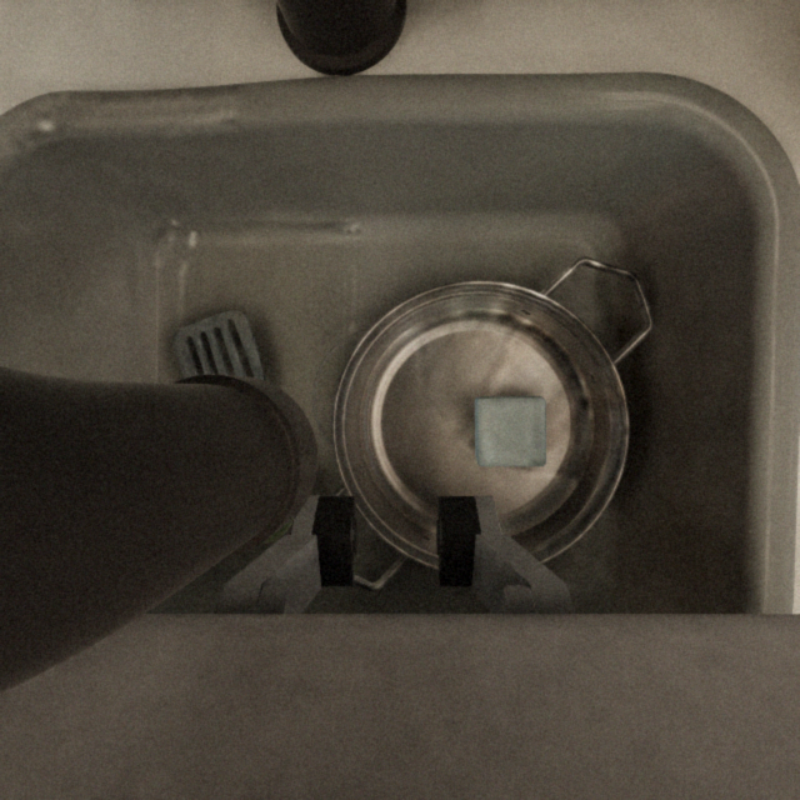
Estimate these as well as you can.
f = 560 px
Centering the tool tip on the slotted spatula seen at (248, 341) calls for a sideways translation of 5.9 cm left.
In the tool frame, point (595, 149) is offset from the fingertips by 5.8 cm right, 8.7 cm up and 5.8 cm forward.
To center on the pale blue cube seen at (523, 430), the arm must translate right.
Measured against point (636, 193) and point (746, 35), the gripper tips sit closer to point (636, 193).
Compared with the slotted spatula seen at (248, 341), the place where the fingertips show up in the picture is lower.
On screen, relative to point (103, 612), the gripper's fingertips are higher.
